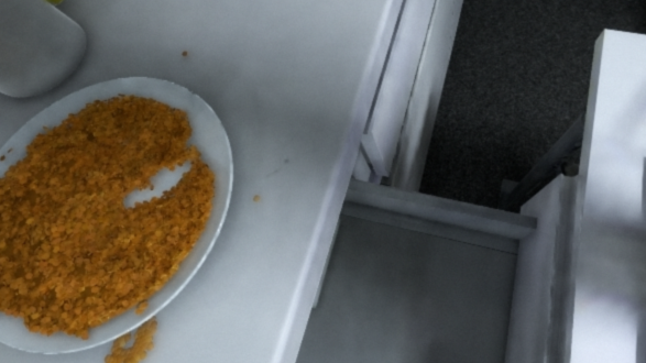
Seen from the camera, the plate at pixel (172, 154) lies at a depth of 27.7 centimeters.
From where the picture was taken, the point at (223, 102) is about 28.6 centimeters away.
The camera is separated from the point at (570, 14) by 109.5 centimeters.
Measured from the camera, the point at (349, 227) is 42.6 centimeters away.
